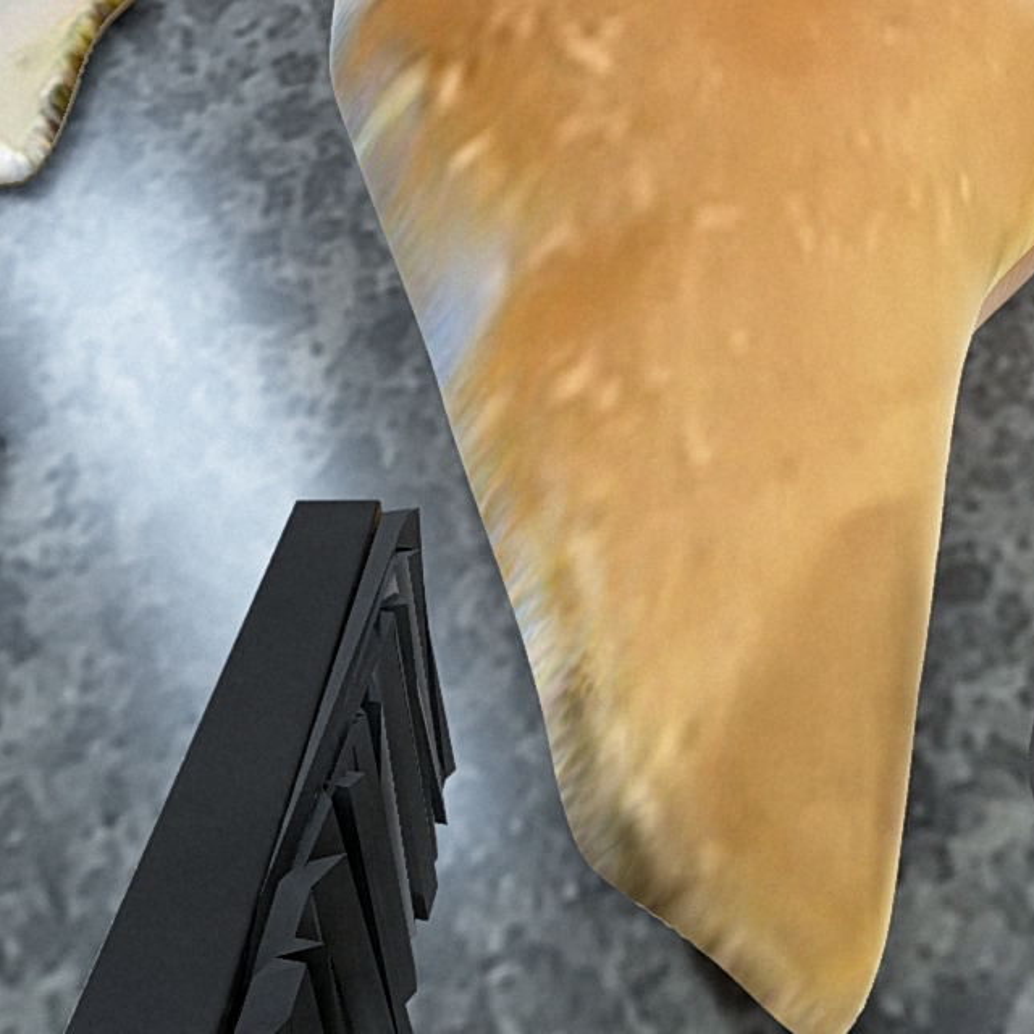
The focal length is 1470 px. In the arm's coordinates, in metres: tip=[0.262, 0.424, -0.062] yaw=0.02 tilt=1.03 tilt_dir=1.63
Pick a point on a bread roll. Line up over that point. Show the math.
Bread roll: at (771, 448)
Spot straight below the gripper: (750, 722)
Gap right in the image ≈ 0.002 m
Gap up in the image ≈ 0.023 m
Image right, in the arm's axes = (cos(yaw), sin(yaw)) = (cos(0.02), sin(0.02)) = (1.000, 0.020)
Image up, in the arm's axes = (-sin(yaw), cos(yaw)) = (-0.020, 1.000)
Move = gap right × image right + gap up × image up = 0.002 × (1.000, 0.020) + 0.023 × (-0.020, 1.000) = (0.002, 0.023) m
Goal = tip + move = (0.262, 0.424) + (0.002, 0.023) = (0.264, 0.447) m
Distance to move = √(0.002² + 0.023²) = 0.023 m
Lined up to begin with (within 0.02 m)? 0.023 ≥ 0.02, so no
